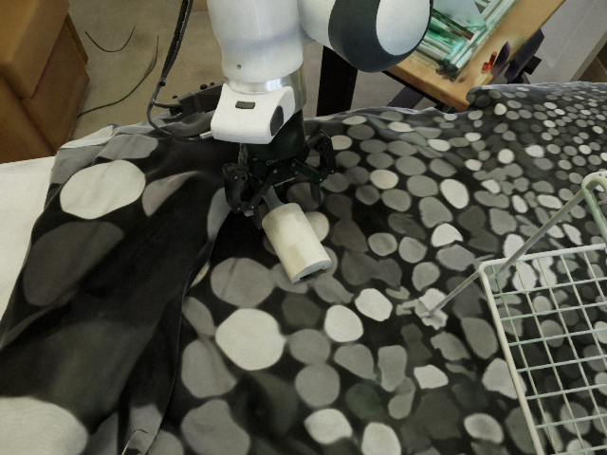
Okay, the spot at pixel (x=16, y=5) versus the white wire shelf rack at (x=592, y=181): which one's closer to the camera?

white wire shelf rack at (x=592, y=181)

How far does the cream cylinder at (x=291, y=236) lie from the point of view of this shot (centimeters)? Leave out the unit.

62.7

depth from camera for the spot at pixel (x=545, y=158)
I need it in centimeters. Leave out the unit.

74.8

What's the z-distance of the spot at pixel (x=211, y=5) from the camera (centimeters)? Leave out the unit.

43.0

